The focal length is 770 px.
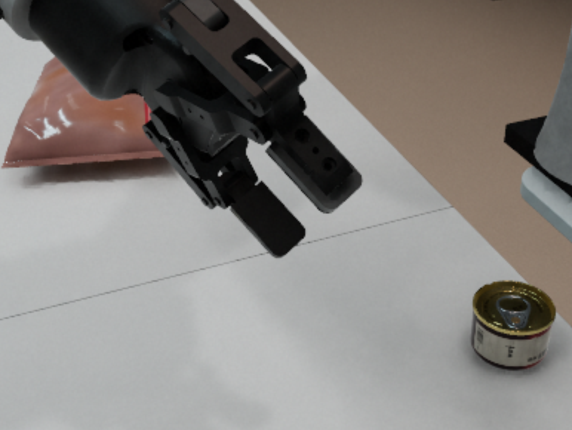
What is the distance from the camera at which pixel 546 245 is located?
1.885m

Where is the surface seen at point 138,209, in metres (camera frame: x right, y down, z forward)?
(-0.136, -0.005, 0.703)

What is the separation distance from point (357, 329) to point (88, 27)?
31.0 cm

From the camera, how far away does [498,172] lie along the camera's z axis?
217.4cm

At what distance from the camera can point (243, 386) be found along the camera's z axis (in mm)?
515

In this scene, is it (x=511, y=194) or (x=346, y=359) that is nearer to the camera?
(x=346, y=359)

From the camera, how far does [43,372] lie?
0.534 m

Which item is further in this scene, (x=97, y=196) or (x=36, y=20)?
(x=97, y=196)

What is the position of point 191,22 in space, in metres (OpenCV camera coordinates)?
(-0.036, -0.074, 0.296)

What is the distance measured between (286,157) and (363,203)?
386mm

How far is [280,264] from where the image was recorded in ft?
2.048

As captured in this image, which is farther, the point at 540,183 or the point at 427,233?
the point at 540,183

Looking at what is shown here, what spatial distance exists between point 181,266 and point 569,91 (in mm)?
365

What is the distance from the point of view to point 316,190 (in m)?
0.312

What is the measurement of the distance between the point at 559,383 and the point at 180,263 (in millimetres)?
303

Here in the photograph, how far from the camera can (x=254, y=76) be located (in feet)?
1.077

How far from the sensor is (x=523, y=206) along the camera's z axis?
2.027 m
